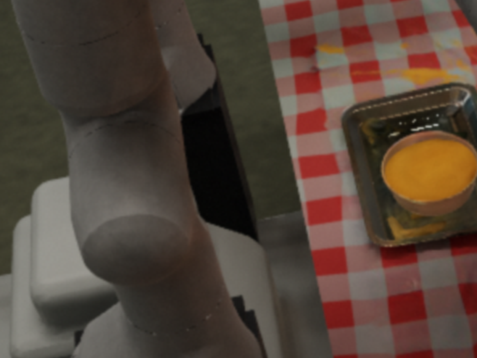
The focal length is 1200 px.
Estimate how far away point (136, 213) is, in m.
1.03
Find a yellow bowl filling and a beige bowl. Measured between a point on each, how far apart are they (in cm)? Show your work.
Yellow bowl filling: at (450, 186), depth ≈ 142.0 cm
Beige bowl: at (434, 205), depth ≈ 141.0 cm
Gap in the image plane ≈ 3.0 cm
Depth gap = 142.0 − 141.0 = 1.0 cm
Total distance = √(gap in the image plane² + depth gap²) = √(3.0² + 1.0²) = 3.2 cm
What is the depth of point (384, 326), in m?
1.36
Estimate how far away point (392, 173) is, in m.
1.46
